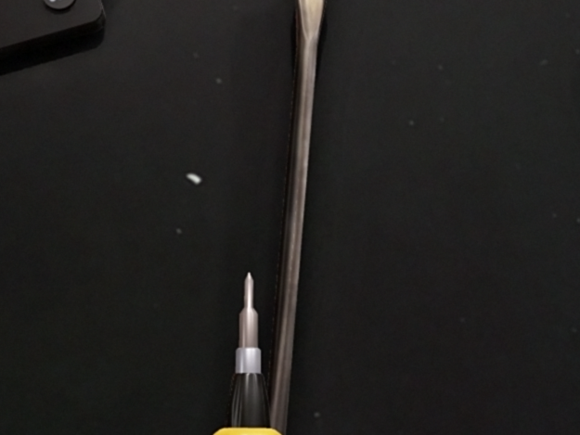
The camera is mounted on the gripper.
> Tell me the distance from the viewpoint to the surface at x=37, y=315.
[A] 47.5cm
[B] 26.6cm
B
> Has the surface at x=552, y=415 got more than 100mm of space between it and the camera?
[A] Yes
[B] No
A
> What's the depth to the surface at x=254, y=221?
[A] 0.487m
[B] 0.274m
B
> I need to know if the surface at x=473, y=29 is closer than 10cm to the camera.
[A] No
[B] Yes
A
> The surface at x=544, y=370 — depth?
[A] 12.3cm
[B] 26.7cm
B
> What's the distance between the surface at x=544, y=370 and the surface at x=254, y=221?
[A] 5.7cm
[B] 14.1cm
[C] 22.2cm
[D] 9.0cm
D
